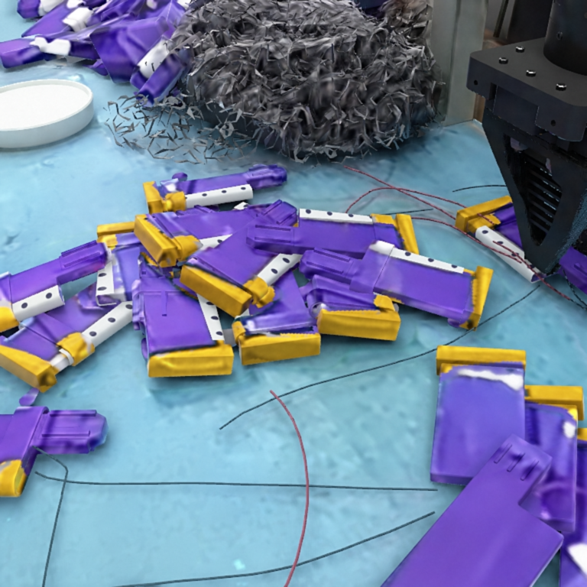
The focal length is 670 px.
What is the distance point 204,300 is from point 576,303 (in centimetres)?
17.3

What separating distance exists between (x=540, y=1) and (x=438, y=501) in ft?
1.03

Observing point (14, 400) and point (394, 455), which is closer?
point (394, 455)

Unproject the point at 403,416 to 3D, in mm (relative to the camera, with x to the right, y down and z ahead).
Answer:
(44, 49, 267)

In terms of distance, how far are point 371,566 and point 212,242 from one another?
175 mm

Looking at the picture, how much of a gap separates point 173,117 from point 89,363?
0.27 metres

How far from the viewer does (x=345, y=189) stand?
411 mm

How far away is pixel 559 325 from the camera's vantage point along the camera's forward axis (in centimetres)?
30.5

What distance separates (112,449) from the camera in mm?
261

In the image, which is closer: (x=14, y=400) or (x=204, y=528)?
(x=204, y=528)

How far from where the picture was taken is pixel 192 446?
0.26m

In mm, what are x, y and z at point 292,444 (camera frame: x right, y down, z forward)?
(0, 58, 259)

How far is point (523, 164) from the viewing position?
0.999 ft

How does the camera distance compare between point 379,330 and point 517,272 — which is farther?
point 517,272

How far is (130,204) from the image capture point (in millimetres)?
408

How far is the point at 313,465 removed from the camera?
0.821 ft

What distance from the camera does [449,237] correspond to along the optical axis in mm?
366
